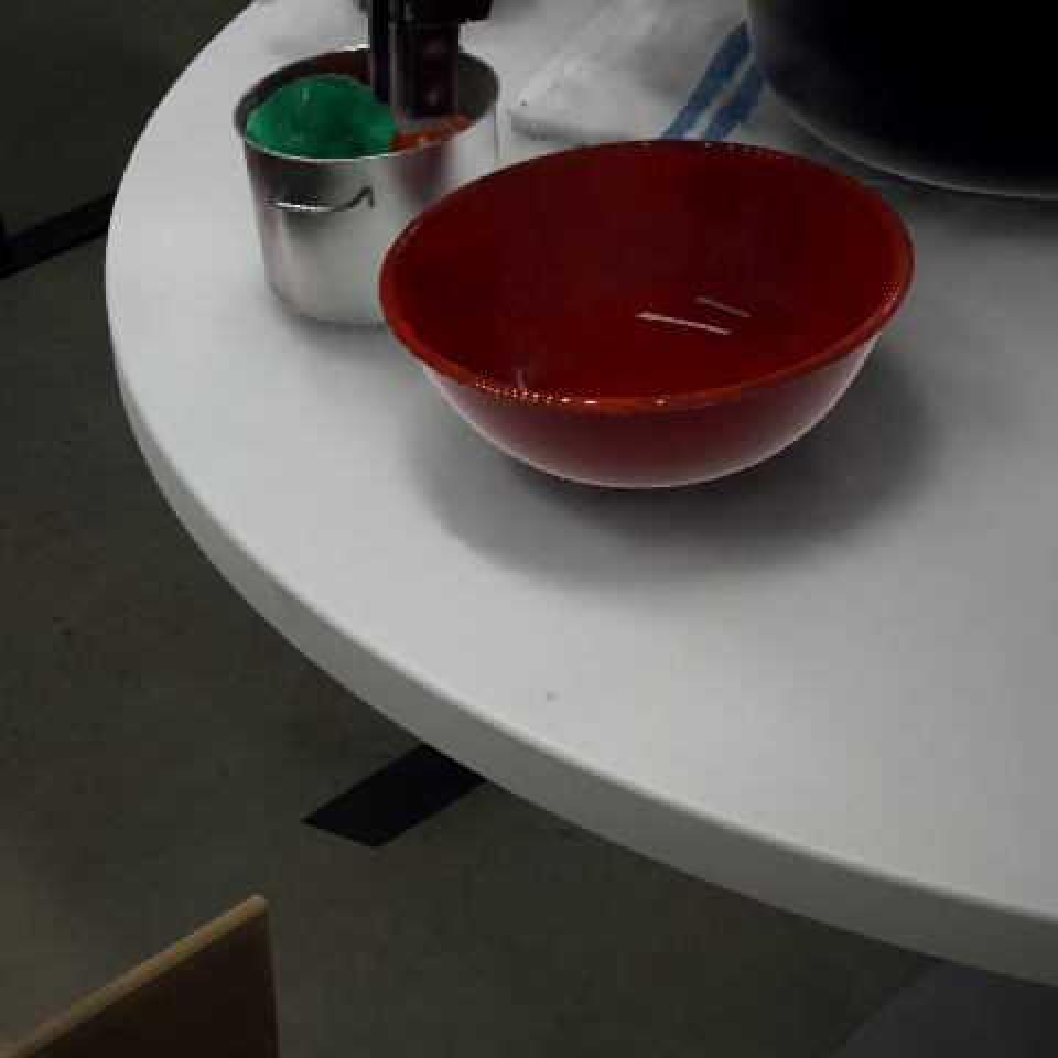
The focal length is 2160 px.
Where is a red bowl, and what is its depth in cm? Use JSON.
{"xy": [541, 307], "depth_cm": 72.5}
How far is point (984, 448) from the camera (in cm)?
65.6
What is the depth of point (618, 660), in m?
0.597
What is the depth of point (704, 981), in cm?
140.6
